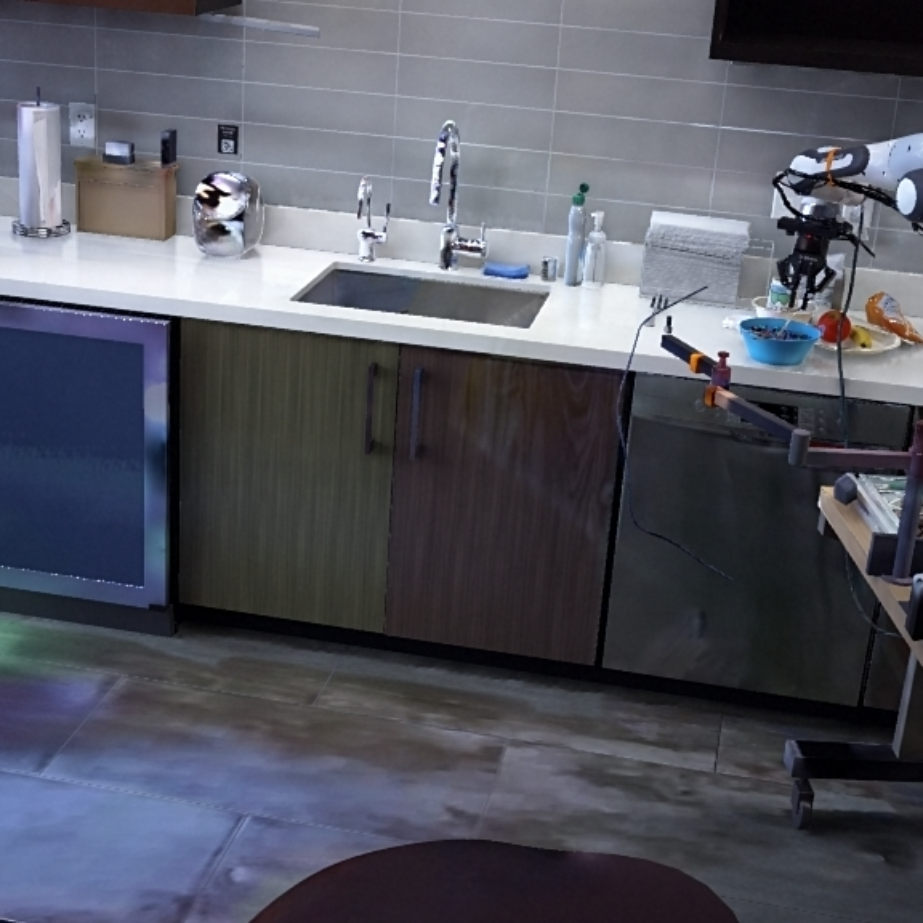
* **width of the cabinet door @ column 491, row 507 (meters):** 0.5
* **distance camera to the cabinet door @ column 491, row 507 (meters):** 3.8
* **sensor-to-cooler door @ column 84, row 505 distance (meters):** 3.9
